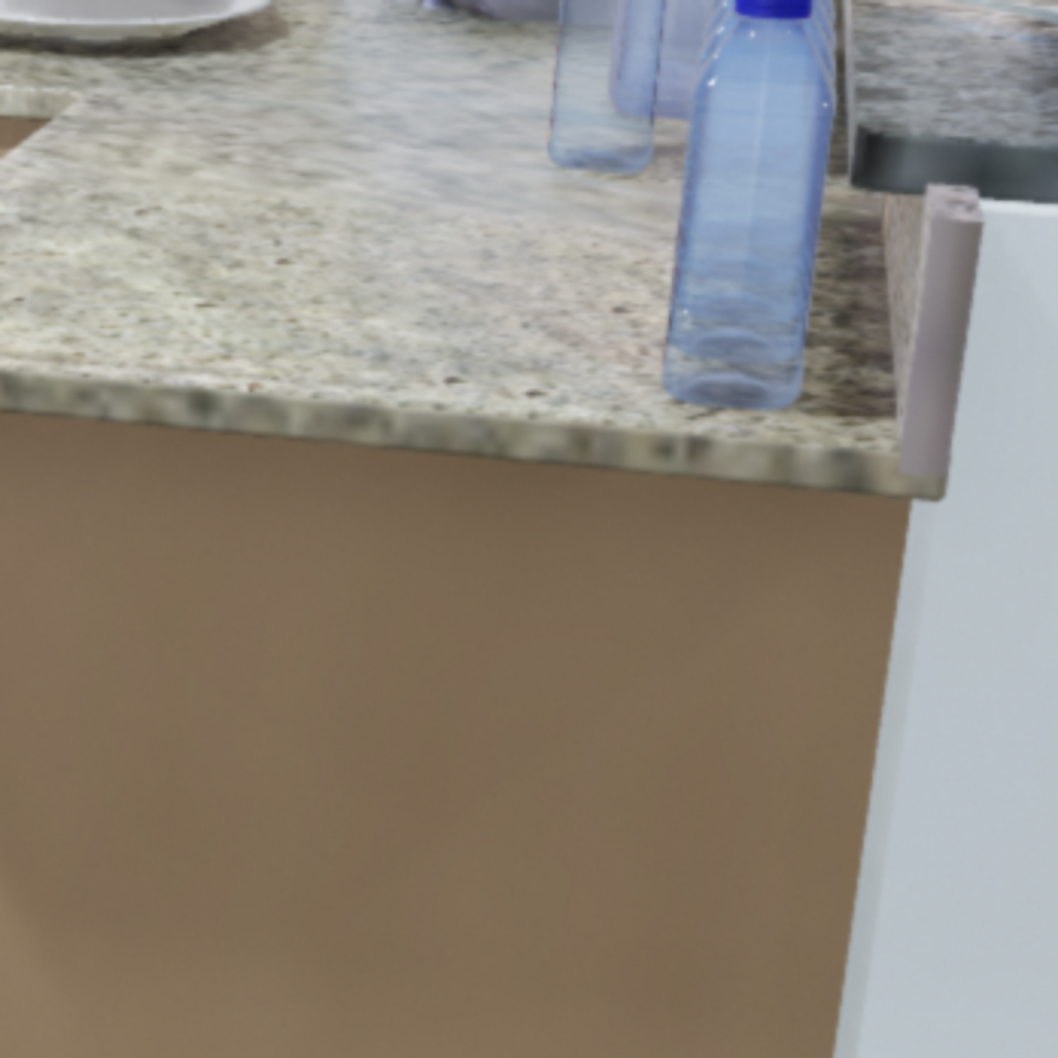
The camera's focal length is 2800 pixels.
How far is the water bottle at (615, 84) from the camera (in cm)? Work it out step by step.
Actual size ≈ 5.7 cm
Endpoints: (553, 79), (656, 88)
Apparent size = √((656 − 553)² + (88 − 79)²) = 103 px
Distance = focal length × actual size ÷ apparent size = 2800 × 5.7 ÷ 103 = 155.0 cm
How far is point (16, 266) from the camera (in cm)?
137.6
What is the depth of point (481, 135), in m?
1.682
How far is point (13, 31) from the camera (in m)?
1.910
